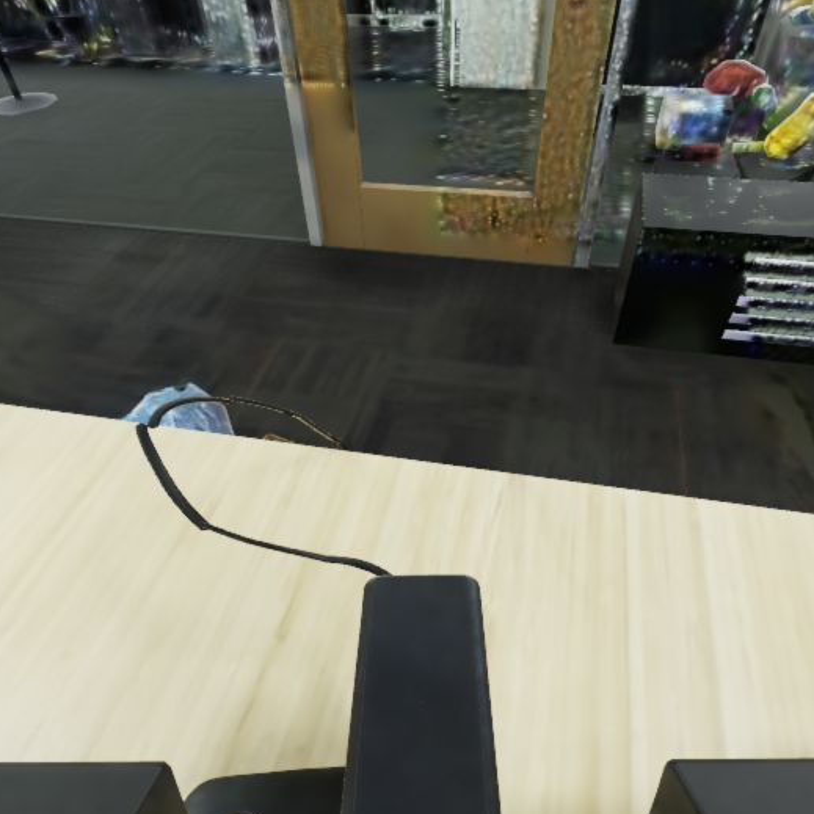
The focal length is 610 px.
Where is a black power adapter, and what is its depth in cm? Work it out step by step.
Position in the image: (436, 764)
Edges: (350, 731), (494, 731)
Apparent size = 494 - 350 = 144 px
Physical size: about 3.0 cm
Depth = focal length * physical size / apparent size = 610 * 3.0 / 144 = 12.7 cm
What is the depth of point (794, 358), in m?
1.727
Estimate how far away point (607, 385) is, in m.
1.702
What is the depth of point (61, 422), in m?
0.371
